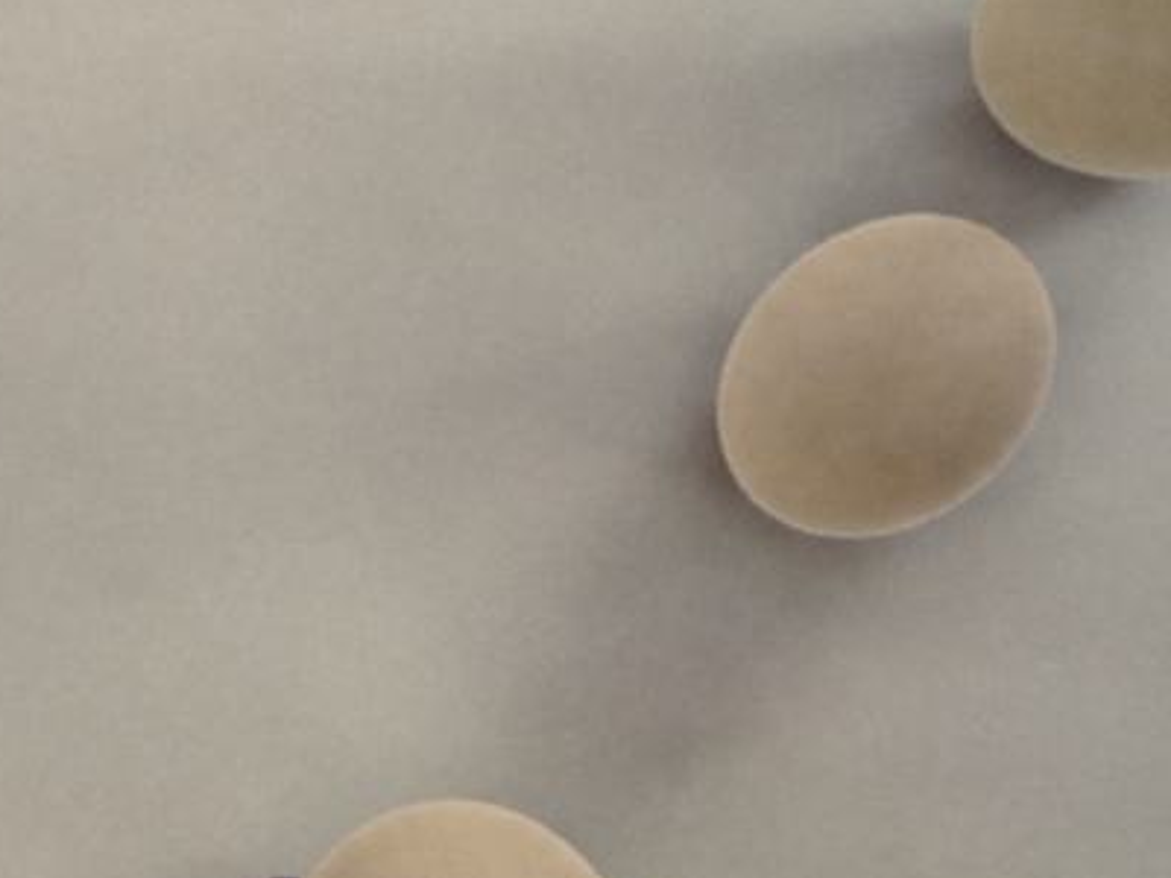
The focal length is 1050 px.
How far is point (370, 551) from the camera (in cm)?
16.4
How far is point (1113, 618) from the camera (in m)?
0.164
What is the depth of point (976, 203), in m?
0.176
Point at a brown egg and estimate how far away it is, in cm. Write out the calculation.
Position in the image: (906, 428)
Opposite edges: (758, 503), (1015, 246)
Size in the image = √((1015 - 758)² + (503 - 246)²) = 363 px
Real size ≈ 4.6 cm
Distance from the camera = focal length · real size / size in the image = 1050 · 4.6 / 363 = 13.3 cm
